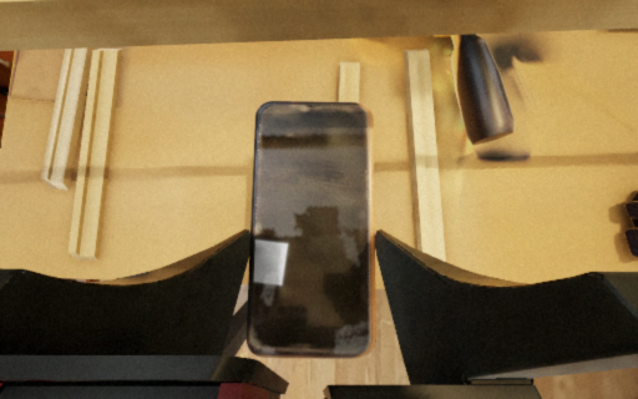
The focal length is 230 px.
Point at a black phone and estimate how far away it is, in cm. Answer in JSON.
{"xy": [320, 245], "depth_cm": 14.7}
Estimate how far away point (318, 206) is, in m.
0.149
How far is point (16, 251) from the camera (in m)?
0.232
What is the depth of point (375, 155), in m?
0.235
